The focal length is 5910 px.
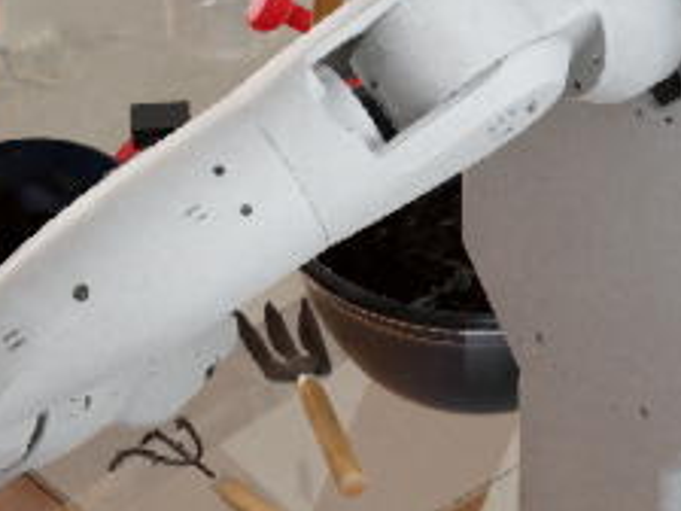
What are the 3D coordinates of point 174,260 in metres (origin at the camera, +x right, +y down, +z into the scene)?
(-0.102, 0.003, 3.655)

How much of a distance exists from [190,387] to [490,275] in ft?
0.72

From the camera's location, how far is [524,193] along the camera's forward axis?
156.72 inches

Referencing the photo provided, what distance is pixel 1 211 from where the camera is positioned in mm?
4501

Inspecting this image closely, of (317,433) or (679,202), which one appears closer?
(679,202)

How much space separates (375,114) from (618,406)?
1.947 ft

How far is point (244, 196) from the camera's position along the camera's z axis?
3662mm

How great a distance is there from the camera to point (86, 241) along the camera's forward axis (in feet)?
12.01

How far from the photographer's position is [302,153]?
3667mm

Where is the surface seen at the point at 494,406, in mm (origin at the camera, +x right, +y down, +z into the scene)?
(114, 112, 4401)

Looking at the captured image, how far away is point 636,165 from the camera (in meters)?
3.86

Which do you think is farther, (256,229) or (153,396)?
(153,396)

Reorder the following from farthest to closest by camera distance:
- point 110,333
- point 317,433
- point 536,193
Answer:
point 317,433
point 536,193
point 110,333

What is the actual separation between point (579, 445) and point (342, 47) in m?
0.43

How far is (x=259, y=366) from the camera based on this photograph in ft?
14.71

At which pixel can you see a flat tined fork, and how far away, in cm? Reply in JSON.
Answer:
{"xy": [308, 390], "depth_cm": 443.6}

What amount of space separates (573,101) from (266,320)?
0.69 m

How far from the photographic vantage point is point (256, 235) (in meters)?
3.67
